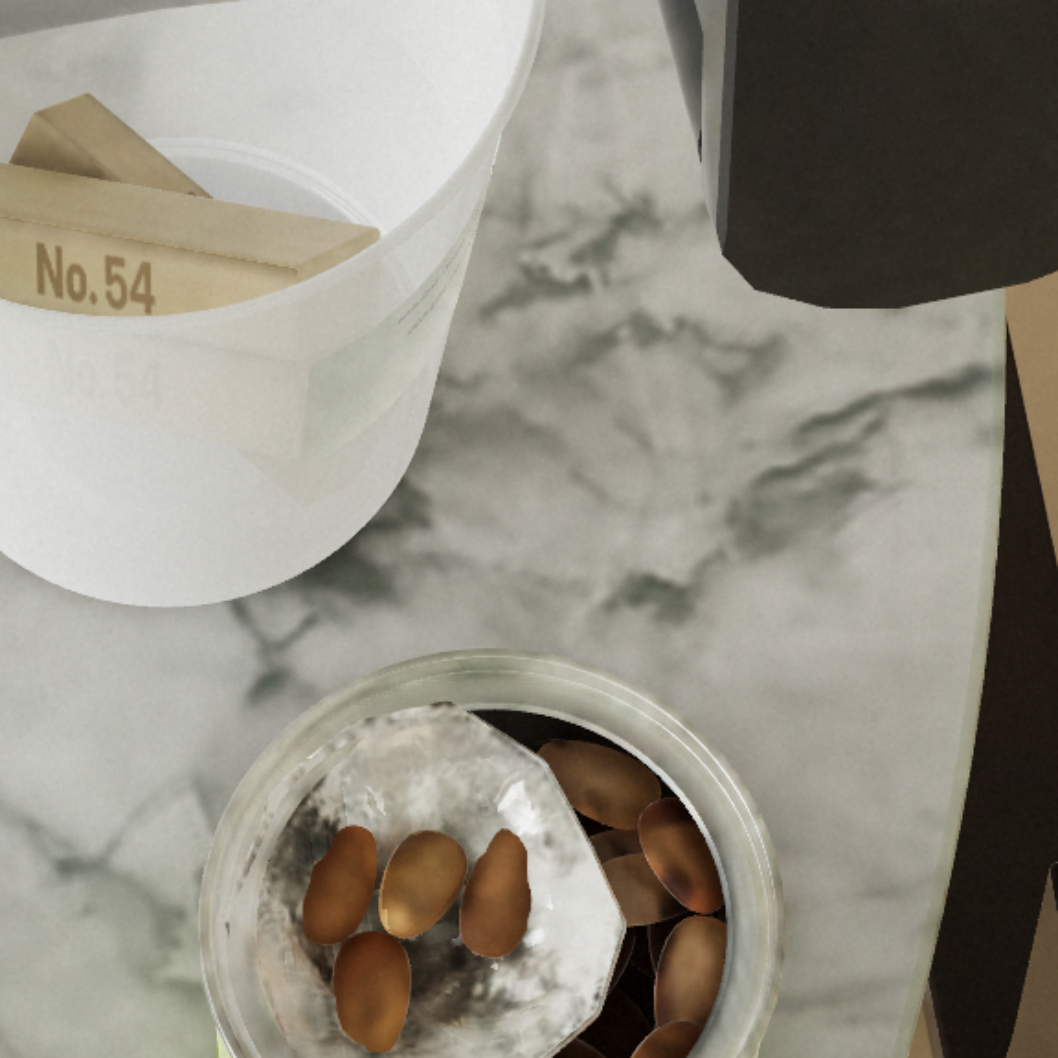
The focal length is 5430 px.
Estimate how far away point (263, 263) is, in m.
0.83
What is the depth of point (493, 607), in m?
0.88
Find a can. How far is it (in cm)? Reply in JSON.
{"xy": [623, 711], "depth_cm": 81.2}
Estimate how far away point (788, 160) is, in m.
0.61
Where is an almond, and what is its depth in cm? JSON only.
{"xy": [487, 913], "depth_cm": 80.7}
